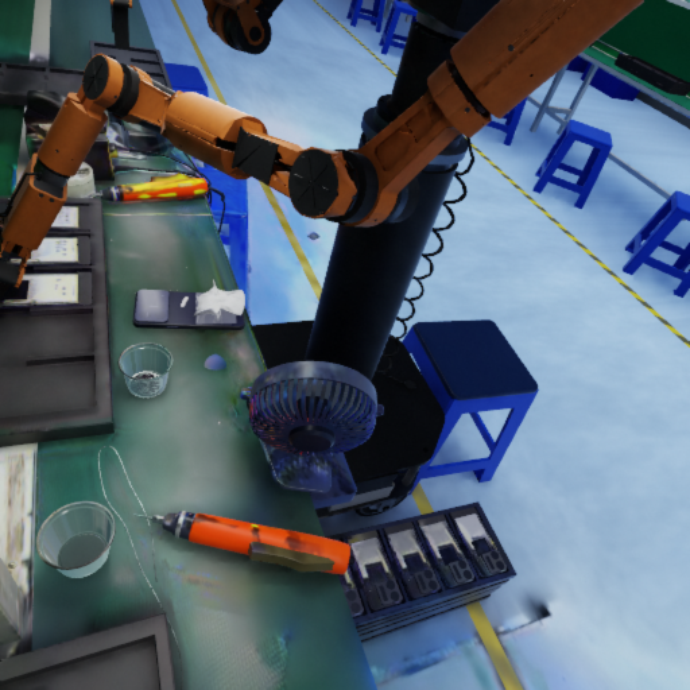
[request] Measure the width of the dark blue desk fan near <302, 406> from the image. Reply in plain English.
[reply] For the dark blue desk fan near <302, 406>, the width is 0.16 m.
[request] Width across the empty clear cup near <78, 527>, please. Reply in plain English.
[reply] The estimated width of the empty clear cup near <78, 527> is 0.07 m.
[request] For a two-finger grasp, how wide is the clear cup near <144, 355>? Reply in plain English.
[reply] To grasp the clear cup near <144, 355>, the gripper must open about 0.07 m.
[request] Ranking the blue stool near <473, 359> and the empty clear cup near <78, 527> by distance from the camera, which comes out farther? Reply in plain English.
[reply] Comparing the blue stool near <473, 359> with the empty clear cup near <78, 527>, the object at greater depth is the blue stool.
